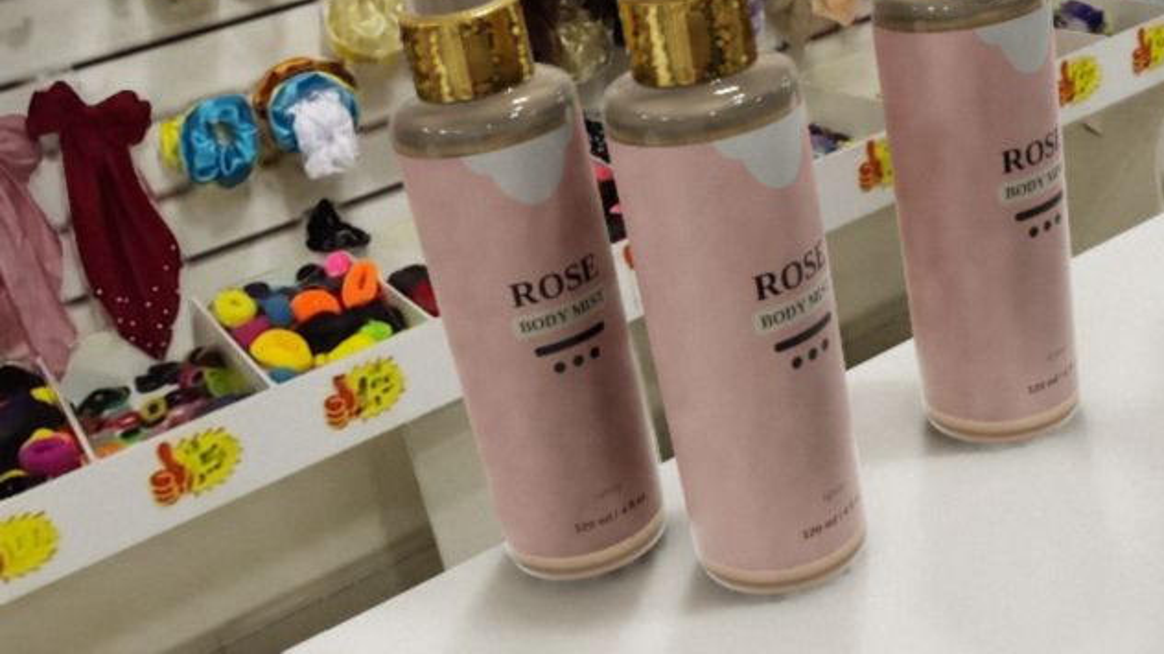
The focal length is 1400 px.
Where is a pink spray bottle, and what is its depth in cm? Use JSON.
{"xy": [765, 448], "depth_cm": 30.1}
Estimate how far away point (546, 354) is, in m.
0.311
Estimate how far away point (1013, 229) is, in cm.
33.2
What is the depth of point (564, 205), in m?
0.303
